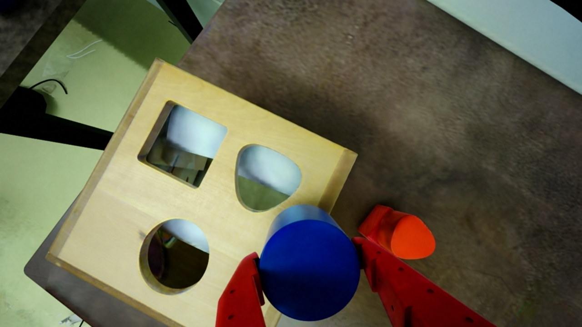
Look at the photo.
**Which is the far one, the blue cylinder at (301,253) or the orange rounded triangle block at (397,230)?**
The orange rounded triangle block

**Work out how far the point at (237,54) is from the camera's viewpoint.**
29.4 cm

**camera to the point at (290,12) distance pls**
29.7 cm

